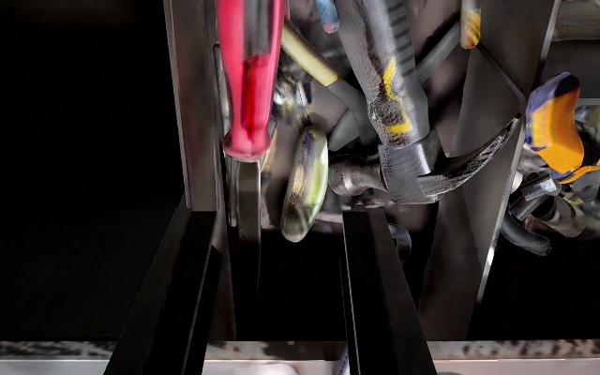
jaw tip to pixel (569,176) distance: 182 mm
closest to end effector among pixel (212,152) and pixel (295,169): pixel (295,169)
